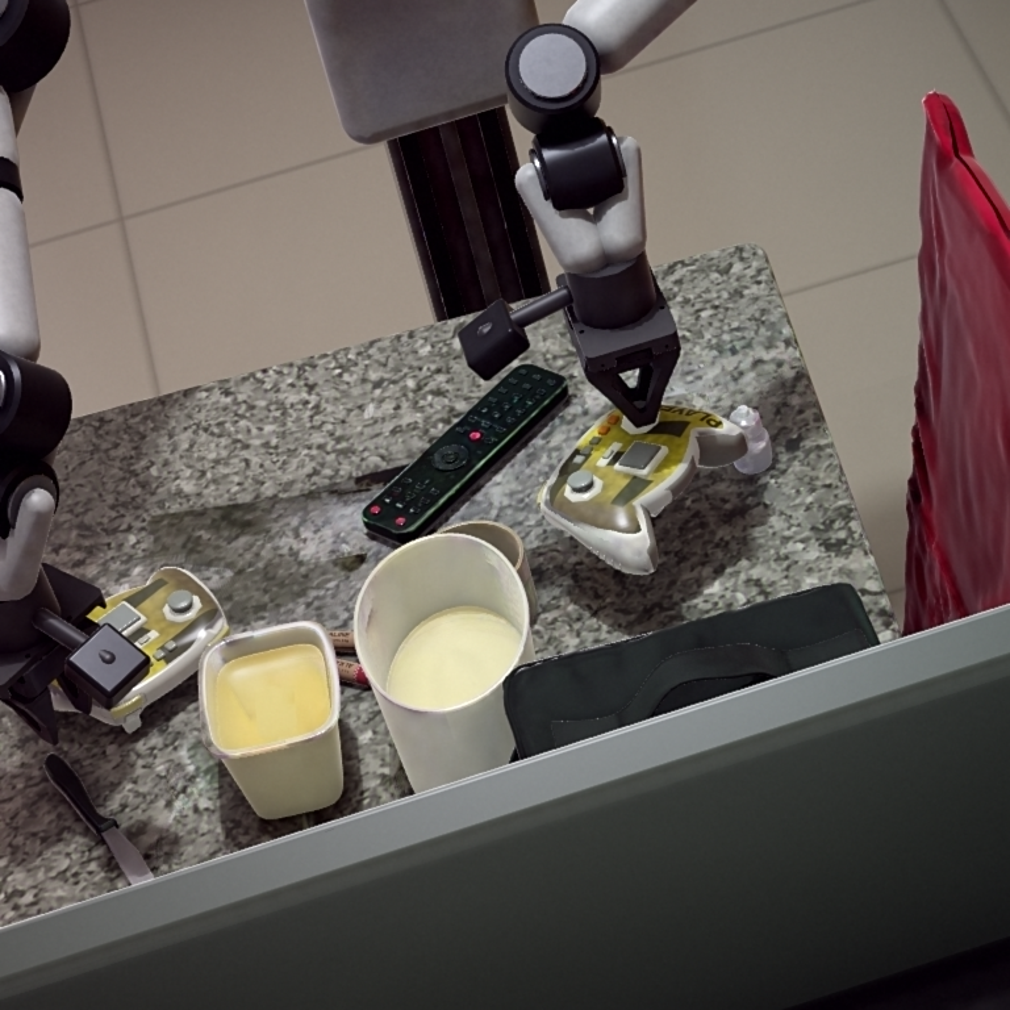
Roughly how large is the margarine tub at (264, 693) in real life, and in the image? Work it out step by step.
Physical size ≈ 13.1 cm
Edge pixels: (260, 628), (284, 816)
Apparent size = sqrt((284 - 260)^2 + (816 - 628)^2) = 190 px
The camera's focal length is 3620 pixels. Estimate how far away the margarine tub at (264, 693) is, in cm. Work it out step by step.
Depth = focal length * physical size / apparent size = 3620 * 13.1 / 190 = 249.6 cm
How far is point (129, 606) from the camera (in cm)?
257.9
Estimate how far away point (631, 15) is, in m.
2.411
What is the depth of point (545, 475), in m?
2.666
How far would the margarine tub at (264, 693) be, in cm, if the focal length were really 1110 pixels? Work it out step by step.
Depth = focal length * physical size / apparent size = 1110 * 13.1 / 190 = 76.5 cm
